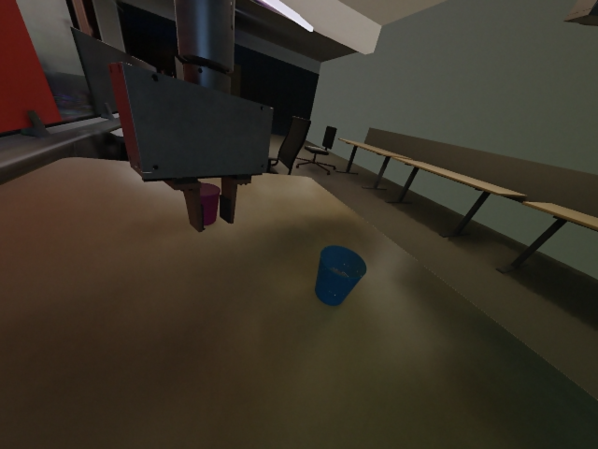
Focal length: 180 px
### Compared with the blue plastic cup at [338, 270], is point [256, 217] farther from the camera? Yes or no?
Yes

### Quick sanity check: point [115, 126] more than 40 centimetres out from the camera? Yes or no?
Yes

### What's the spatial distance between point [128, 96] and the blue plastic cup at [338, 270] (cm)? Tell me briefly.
About 33.9 centimetres apart.

